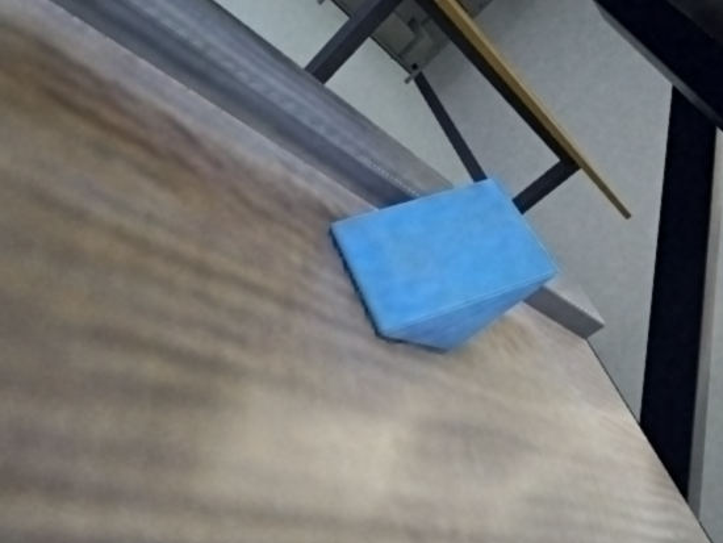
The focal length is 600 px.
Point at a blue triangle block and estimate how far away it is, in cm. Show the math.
Pixel: (455, 237)
Endpoints: (420, 198), (481, 329)
Size in the image = √((481 - 420)² + (329 - 198)²) = 145 px
True size ≈ 3.2 cm
Distance = focal length × true size / size in the image = 600 × 3.2 / 145 = 13.2 cm
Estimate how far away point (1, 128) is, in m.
0.074
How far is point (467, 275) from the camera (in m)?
0.123
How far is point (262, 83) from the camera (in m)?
0.128
